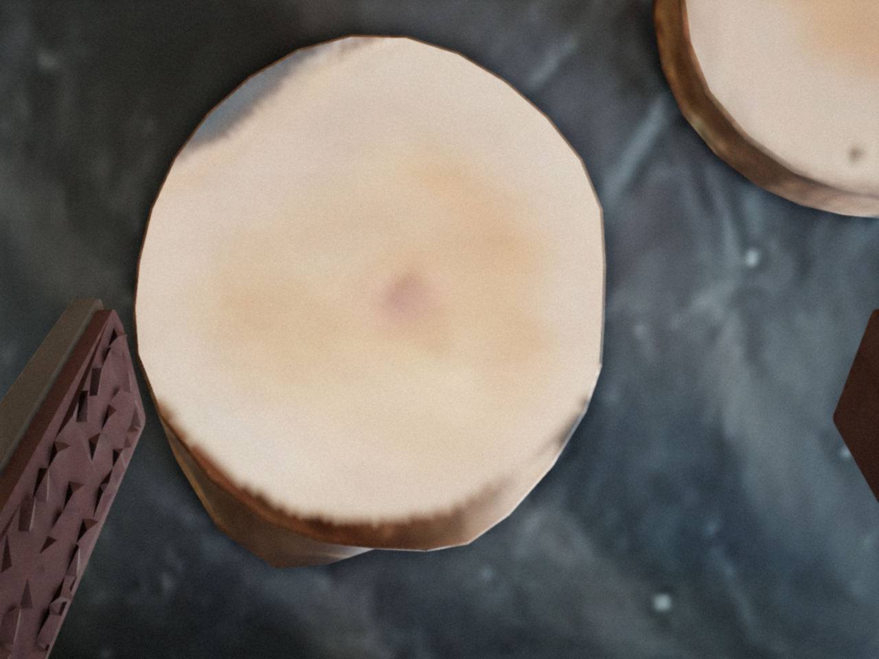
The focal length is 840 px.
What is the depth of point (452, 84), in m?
0.14
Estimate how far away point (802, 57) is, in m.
0.14
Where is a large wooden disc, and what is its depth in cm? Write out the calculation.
Pixel: (362, 349)
Opposite edges: (352, 34), (387, 549)
Span in the image = sqrt((387 - 352)^2 + (549 - 34)^2) = 516 px
True span: about 8.7 cm
Depth = focal length * true span / span in the image = 840 * 8.7 / 516 = 14.2 cm
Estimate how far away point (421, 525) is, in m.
0.14
